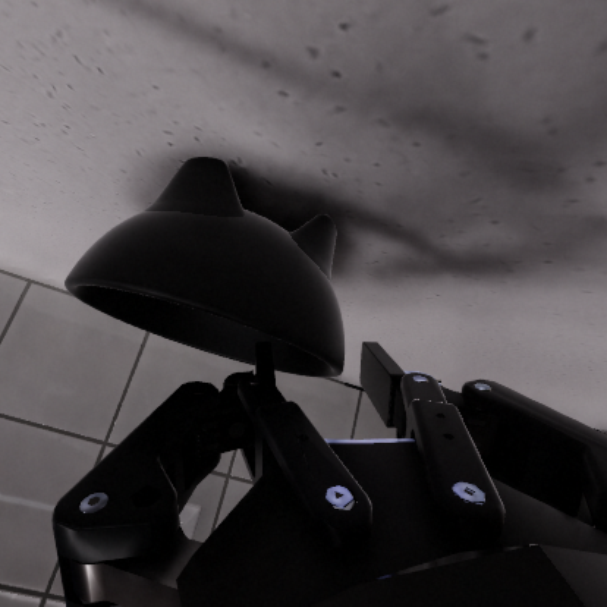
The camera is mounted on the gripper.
[INFO] the point at (292, 349) sideways distance from gripper (centimeters; count right as positive): -0.8
[INFO] side offset from the jaws to the point at (248, 349) (centimeters; positive means right): -3.2
[INFO] the point at (248, 349) depth (centimeters): 21.3
[INFO] jaw tips to the point at (292, 349) forward along the tool axis (centimeters): 2.5
